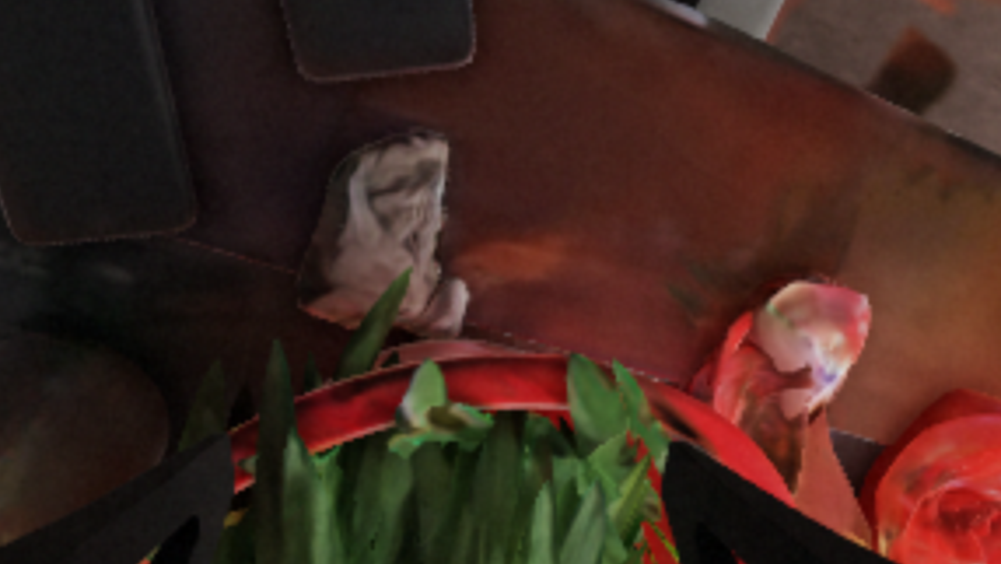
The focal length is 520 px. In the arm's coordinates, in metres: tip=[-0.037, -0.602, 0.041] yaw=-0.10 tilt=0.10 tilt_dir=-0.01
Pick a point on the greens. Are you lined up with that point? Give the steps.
Greens: at (582, 446)
Going straight down, the gripper lands at: (439, 373)
Error right in the picture ≈ 0.050 m
Error up in the picture ≈ -0.044 m
Picture right, in the arm's axes = (cos(yaw), sin(yaw)) = (cos(-0.10), sin(-0.10)) = (0.995, -0.100)
Picture up, in the arm's axes = (-sin(yaw), cos(yaw)) = (0.100, 0.995)
Move = error right · picture right + error up · picture up = 0.050 · (0.995, -0.100) + (-0.044) · (0.100, 0.995) = (0.045, -0.049) m
Target = tip + move = (-0.037, -0.602) + (0.045, -0.049) = (0.008, -0.651) m
Length of the move = √(0.045² + (-0.049)²) = 0.067 m
Lined up (within 0.02 m)? 0.067 ≥ 0.02, so no
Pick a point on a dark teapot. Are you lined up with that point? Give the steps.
Dark teapot: at (22, 474)
Going straight down, the gripper lands at: (439, 373)
Error right in the picture ≈ -0.156 m
Error up in the picture ≈ -0.080 m
Picture right, in the arm's axes = (cos(yaw), sin(yaw)) = (cos(-0.10), sin(-0.10)) = (0.995, -0.100)
Picture up, in the arm's axes = (-sin(yaw), cos(yaw)) = (0.100, 0.995)
Move = error right · picture right + error up · picture up = -0.156 · (0.995, -0.100) + (-0.080) · (0.100, 0.995) = (-0.163, -0.064) m
Target = tip + move = (-0.037, -0.602) + (-0.163, -0.064) = (-0.200, -0.666) m
Length of the move = √((-0.163)² + (-0.064)²) = 0.175 m
Lined up (within 0.02 m)? 0.175 ≥ 0.02, so no
